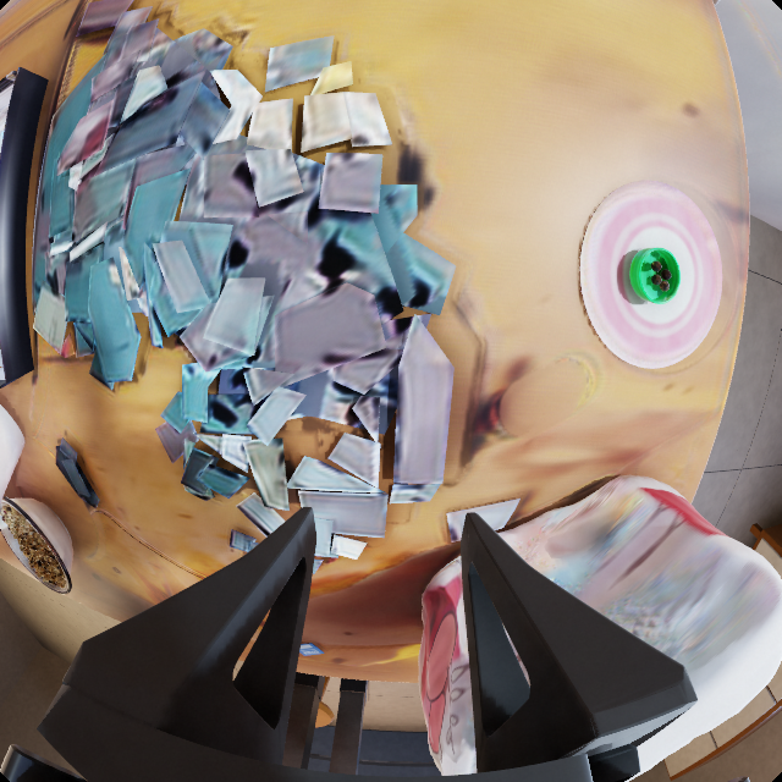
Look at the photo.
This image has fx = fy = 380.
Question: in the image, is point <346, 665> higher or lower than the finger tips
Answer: lower

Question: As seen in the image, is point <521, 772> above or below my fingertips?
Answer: below

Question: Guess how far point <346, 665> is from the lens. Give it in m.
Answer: 0.288

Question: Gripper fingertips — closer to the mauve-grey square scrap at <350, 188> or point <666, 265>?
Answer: mauve-grey square scrap at <350, 188>

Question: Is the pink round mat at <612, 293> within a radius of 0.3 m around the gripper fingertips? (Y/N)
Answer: Y

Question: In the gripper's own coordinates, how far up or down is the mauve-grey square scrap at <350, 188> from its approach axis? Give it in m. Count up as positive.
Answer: +0.100

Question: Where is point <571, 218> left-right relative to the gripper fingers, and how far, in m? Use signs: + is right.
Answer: +0.088

